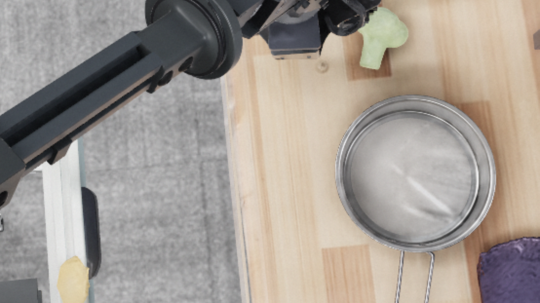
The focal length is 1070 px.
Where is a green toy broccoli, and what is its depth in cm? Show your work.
Location: (377, 29)
Endpoints: (361, 55), (398, 17)
Apparent size = sqrt((398 - 361)^2 + (55 - 17)^2) = 53 px
Actual size ≈ 3.5 cm
Depth = focal length * actual size / apparent size = 1070 * 3.5 / 53 = 70.7 cm
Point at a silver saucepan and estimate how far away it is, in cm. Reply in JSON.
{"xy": [410, 162], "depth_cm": 70.7}
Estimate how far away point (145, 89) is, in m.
0.462
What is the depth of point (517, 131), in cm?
70.5
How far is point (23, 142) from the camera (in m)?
0.403
